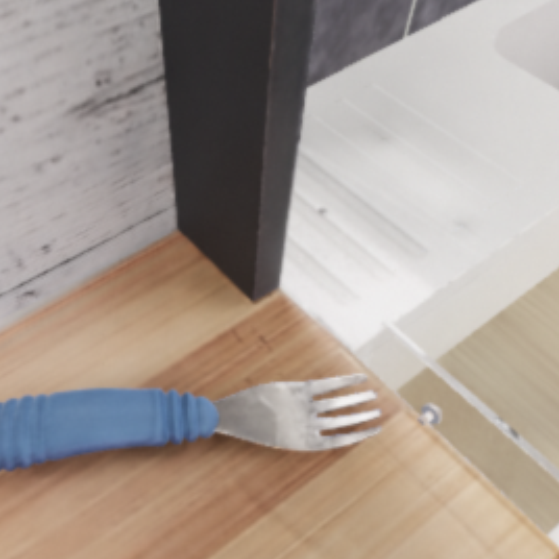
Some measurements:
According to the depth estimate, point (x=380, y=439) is 19 cm from the camera.
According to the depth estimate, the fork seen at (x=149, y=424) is 17 cm from the camera.
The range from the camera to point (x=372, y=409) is 19 cm.
